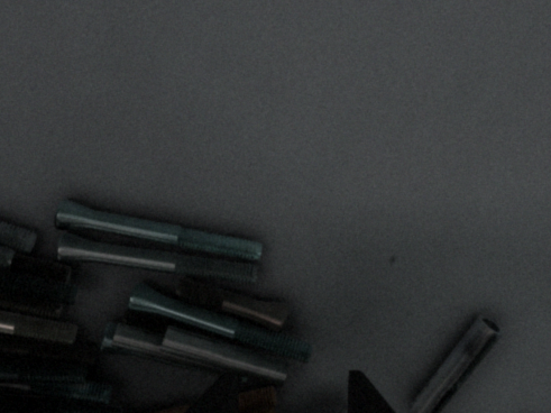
Is distance camera to the silver bolt seen at <159, 263> smaller than 10 in? Answer in JSON.
=> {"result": true}
How far is the metal cylinder seen at <263, 364> located from pixel <161, 52>? (in inches) Round it. Answer in JSON.
=> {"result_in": 4}
Estimate depth: the metal cylinder seen at <263, 364>. (in inches) Round it. Answer in JSON.
=> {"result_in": 9}
